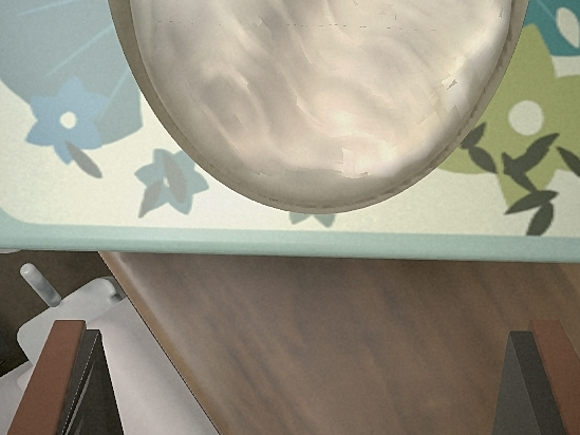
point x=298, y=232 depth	6.1 inches
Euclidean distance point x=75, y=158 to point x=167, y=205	0.6 inches
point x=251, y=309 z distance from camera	11.2 inches
